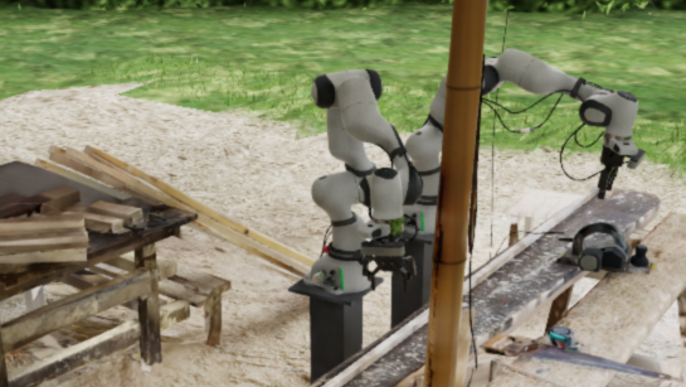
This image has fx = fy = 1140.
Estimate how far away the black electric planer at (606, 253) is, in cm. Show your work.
Actual size ≈ 16.1 cm
Edges: (605, 270), (608, 223)
Size in the image = √((608 - 605)² + (270 - 223)²) = 47 px
Depth = focal length × actual size / size in the image = 1140 × 16.1 / 47 = 390.5 cm
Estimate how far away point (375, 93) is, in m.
3.458
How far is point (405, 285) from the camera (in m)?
3.255
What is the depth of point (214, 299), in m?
4.731
